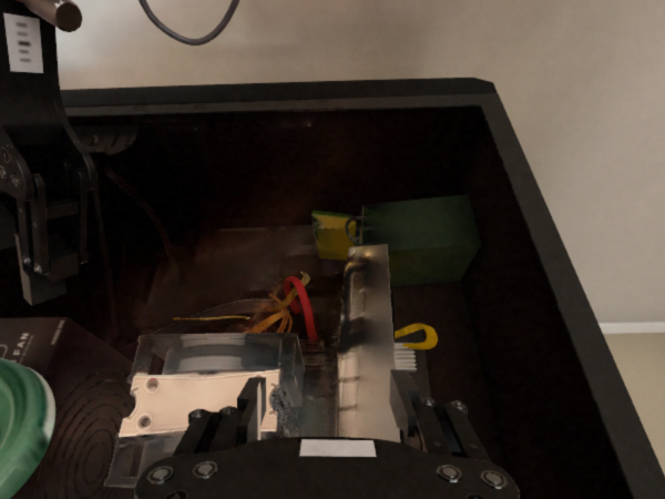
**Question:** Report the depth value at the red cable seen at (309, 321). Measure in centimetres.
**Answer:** 33

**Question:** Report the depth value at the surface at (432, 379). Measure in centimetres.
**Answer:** 36

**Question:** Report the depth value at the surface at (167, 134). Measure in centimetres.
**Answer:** 34

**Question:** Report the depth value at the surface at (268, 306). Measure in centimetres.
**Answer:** 39

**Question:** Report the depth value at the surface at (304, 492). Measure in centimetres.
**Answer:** 9

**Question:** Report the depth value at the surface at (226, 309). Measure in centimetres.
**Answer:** 39

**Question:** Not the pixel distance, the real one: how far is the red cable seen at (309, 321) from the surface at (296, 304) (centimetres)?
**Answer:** 7

